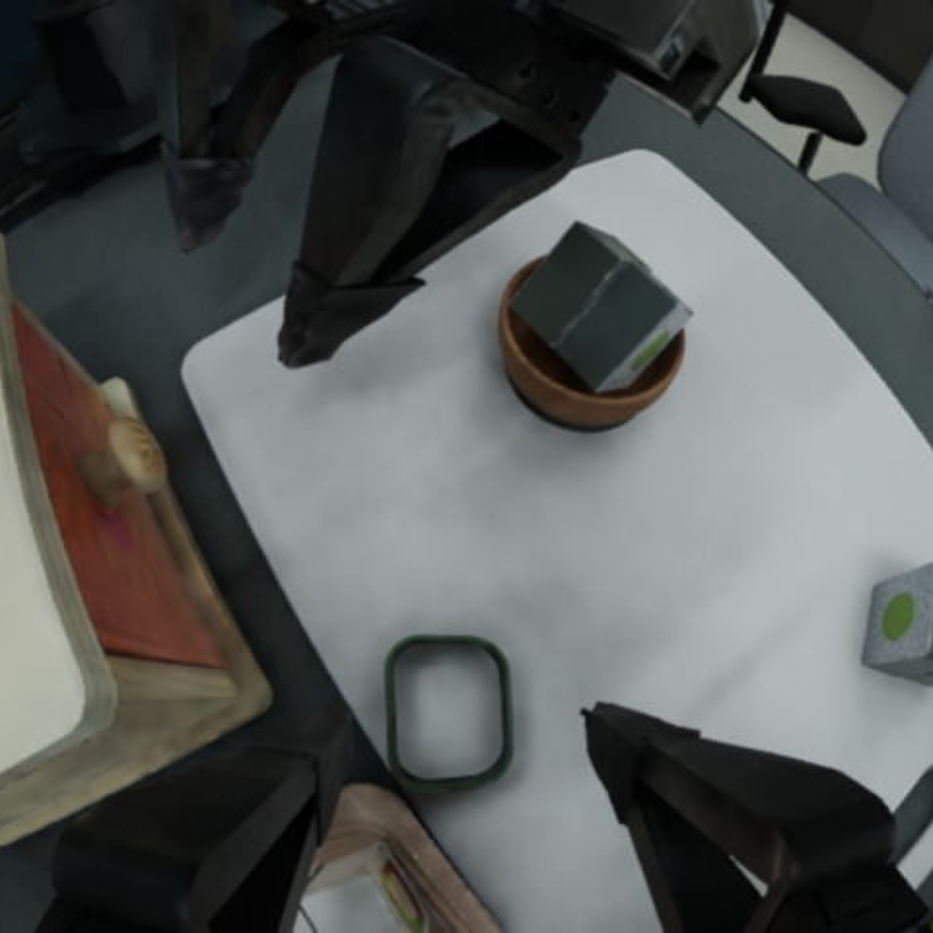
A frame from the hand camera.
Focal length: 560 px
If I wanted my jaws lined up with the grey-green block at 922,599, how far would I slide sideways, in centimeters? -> About 16.3 cm right, I think.
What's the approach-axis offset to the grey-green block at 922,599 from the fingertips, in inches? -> Approx. 0.7 in.
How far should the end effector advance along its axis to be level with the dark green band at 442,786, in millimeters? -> 10 mm.
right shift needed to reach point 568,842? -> yes
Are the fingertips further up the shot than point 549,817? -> Yes.
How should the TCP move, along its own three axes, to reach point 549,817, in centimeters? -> The gripper should go 2.8 cm right, 5.4 cm down and 1.5 cm forward.
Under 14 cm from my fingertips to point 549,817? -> yes
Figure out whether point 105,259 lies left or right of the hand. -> Going by the photo, left.
